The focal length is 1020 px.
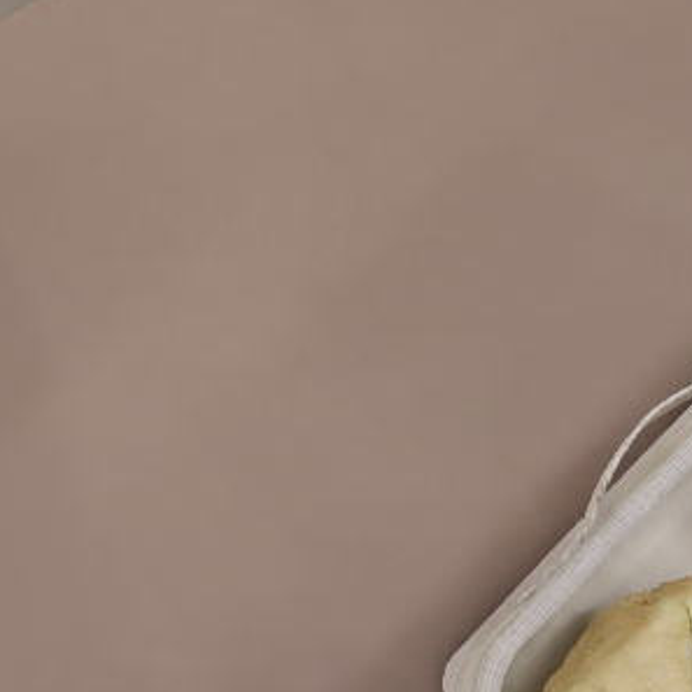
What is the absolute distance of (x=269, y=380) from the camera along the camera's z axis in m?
0.401

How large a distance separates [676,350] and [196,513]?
7.60 inches

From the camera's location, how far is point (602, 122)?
425mm

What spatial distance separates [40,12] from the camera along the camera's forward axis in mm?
451

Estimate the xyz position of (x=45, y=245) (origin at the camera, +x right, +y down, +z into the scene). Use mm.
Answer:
(-126, -42, 421)

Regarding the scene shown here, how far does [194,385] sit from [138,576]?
77mm

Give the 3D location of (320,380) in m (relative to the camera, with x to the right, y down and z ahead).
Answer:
(-0.010, 0.014, 0.400)

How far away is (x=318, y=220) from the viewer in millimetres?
419

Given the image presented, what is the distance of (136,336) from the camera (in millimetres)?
408

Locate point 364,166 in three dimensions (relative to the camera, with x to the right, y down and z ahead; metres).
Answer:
(0.007, -0.074, 0.424)

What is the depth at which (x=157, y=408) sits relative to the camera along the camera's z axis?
15.74 inches

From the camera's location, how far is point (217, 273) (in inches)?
16.31

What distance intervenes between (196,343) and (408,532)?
0.366ft

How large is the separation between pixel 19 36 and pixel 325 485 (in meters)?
0.243

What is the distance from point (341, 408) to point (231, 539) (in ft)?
0.214

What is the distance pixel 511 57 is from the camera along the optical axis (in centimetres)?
43.5

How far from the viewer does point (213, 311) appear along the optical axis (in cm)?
41.0
